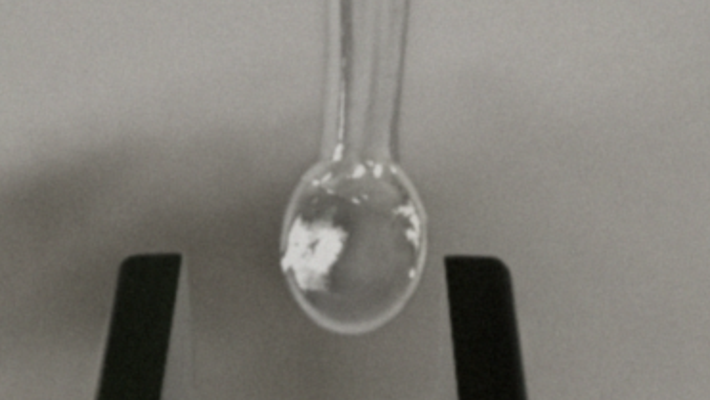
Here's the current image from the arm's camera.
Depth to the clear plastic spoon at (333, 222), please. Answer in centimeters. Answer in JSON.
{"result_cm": 25.5}
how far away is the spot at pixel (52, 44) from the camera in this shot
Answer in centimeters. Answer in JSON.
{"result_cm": 23.5}
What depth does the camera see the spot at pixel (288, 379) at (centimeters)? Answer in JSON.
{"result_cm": 28.0}
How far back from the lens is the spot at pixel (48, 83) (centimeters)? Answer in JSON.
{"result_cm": 24.0}
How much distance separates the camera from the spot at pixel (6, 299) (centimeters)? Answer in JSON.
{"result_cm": 26.8}
